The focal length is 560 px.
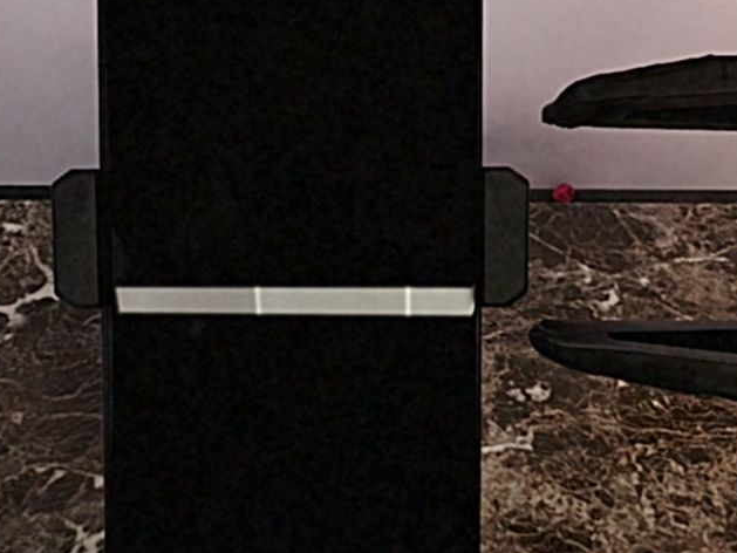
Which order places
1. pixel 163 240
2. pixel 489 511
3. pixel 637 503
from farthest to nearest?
pixel 637 503, pixel 489 511, pixel 163 240

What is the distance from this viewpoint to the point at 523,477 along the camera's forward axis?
32.0 cm

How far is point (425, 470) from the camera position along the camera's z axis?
108mm

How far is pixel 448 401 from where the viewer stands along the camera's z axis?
4.24 inches

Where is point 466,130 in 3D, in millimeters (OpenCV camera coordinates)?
(17, -27, 105)

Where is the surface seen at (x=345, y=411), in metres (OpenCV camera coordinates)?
(-0.005, 0.025, 0.106)

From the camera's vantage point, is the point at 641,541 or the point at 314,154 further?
the point at 641,541

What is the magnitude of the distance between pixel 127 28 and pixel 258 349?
64mm

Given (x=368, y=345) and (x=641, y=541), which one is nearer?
(x=368, y=345)

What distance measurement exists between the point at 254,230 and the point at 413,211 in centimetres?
3.0

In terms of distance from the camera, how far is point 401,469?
0.108m

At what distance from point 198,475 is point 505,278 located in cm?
6.7

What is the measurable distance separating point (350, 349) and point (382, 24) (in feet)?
0.198

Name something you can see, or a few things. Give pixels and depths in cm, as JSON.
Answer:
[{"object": "tall black phone stand", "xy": [504, 207], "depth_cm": 10.2}]

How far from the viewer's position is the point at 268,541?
4.16 inches

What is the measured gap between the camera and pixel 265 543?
0.106 m

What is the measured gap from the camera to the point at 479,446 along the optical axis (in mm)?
109

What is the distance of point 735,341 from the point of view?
0.143 m
